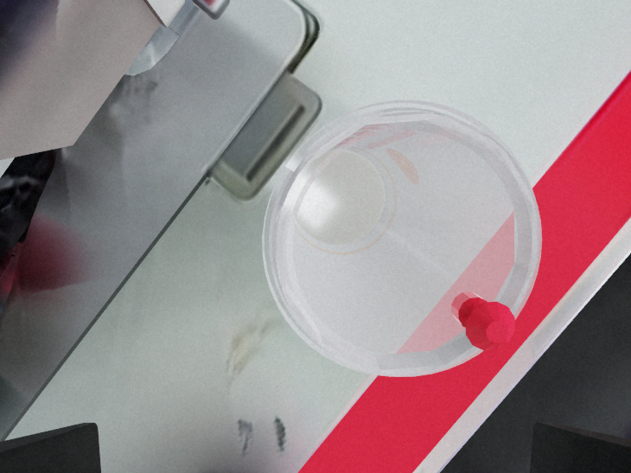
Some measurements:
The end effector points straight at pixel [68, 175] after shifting 13.8 cm to the left and 4.1 cm up.
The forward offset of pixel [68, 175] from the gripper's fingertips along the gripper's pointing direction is 23.2 cm.
